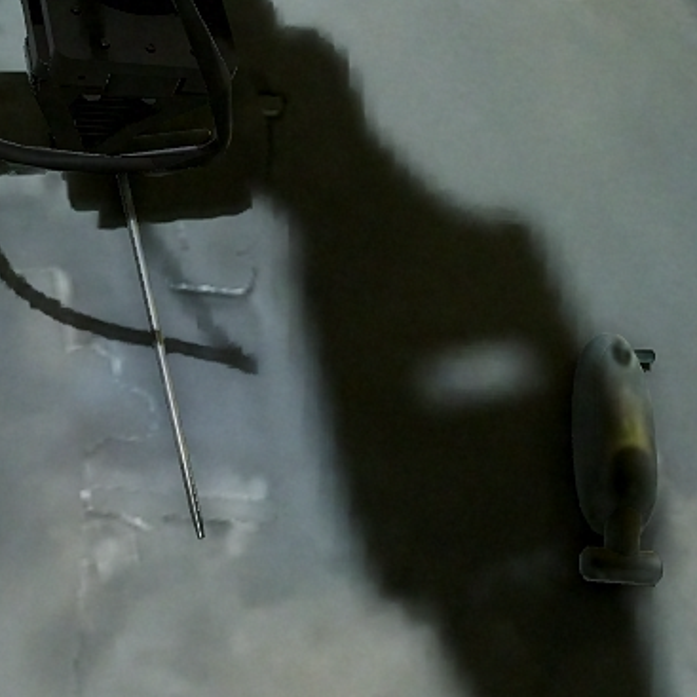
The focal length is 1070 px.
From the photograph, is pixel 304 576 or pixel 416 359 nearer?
pixel 304 576

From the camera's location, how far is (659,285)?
496 millimetres

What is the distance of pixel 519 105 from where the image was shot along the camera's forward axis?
1.738 ft

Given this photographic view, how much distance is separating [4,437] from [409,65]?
0.869 ft

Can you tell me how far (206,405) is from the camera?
42.9cm

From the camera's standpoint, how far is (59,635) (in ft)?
1.26

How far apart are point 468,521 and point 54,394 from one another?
16.9 centimetres

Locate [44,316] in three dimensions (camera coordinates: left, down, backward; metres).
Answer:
(0.122, -0.013, -0.434)

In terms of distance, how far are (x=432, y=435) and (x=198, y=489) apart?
9.7 cm

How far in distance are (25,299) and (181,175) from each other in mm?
89

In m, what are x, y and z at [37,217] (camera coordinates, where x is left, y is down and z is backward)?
(0.131, -0.055, -0.453)

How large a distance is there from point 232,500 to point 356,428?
0.06 meters

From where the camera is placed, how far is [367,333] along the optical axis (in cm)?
45.7

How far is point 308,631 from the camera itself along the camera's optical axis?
398 millimetres

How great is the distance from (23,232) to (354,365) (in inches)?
5.84

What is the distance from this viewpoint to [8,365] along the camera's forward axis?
0.42 meters

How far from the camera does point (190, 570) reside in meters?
0.40

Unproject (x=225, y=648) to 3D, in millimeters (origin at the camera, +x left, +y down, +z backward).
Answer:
(44, 106, -391)

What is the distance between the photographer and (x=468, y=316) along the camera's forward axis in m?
0.47

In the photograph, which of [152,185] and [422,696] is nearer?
[422,696]
